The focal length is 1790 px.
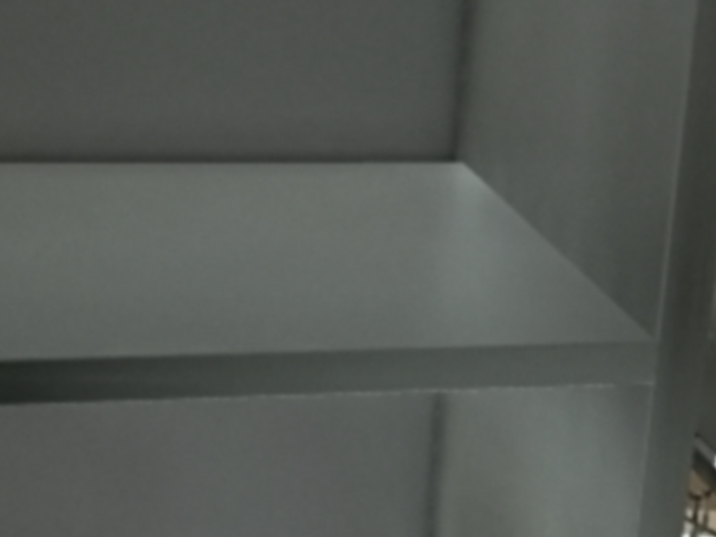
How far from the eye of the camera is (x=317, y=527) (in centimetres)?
102.7

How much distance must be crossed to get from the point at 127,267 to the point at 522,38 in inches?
9.21

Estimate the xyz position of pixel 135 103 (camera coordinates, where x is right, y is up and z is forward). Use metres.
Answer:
(-0.115, 0.085, 0.934)

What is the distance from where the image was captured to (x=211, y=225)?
32.52 inches

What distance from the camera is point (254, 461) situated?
100.7 centimetres

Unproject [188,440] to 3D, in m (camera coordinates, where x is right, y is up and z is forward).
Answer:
(-0.095, -0.096, 0.994)

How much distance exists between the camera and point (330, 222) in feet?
2.758

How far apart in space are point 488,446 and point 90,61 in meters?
0.284

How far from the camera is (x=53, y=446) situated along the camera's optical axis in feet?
3.210

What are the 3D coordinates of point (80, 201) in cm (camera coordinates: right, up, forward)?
(-13.1, 3.1, 85.4)

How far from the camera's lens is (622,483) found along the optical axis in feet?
2.416

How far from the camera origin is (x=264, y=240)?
31.72 inches

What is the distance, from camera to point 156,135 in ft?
3.088

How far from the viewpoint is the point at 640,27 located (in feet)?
2.345

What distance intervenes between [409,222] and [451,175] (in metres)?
0.100
